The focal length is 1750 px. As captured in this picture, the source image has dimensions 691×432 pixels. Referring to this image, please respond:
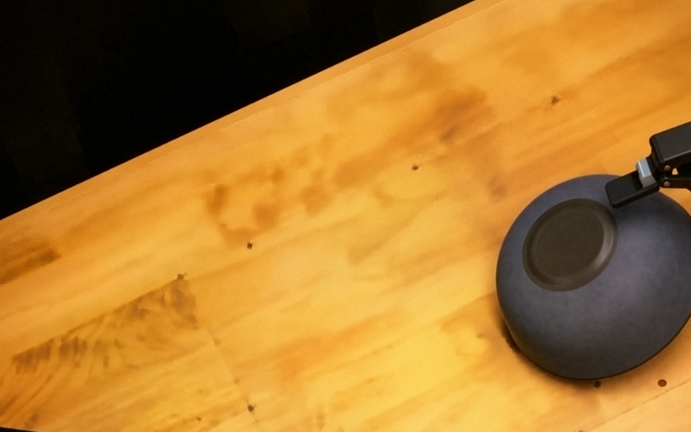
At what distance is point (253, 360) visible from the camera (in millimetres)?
1431

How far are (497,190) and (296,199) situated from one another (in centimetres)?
17.6

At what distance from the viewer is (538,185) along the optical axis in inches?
58.74

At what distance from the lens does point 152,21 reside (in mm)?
1561

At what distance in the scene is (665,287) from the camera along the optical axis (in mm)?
1306

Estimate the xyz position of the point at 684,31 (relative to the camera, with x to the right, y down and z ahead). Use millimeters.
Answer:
(304, -165, 1571)

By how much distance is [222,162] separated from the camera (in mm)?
1568

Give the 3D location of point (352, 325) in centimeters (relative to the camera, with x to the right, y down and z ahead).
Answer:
(0.6, 9.0, 143.6)

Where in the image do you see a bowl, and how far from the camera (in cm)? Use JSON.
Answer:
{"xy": [572, 315], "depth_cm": 131.1}

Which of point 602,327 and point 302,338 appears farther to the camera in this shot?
point 302,338

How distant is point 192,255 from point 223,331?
88 mm

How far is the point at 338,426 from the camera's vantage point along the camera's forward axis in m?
1.379

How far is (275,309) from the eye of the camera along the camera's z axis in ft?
4.785

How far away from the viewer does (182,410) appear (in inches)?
55.63

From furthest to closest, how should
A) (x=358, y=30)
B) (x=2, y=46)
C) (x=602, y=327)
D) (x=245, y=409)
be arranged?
(x=358, y=30), (x=2, y=46), (x=245, y=409), (x=602, y=327)

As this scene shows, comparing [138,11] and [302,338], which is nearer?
[302,338]

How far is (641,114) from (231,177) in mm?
364

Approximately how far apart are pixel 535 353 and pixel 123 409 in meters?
0.338
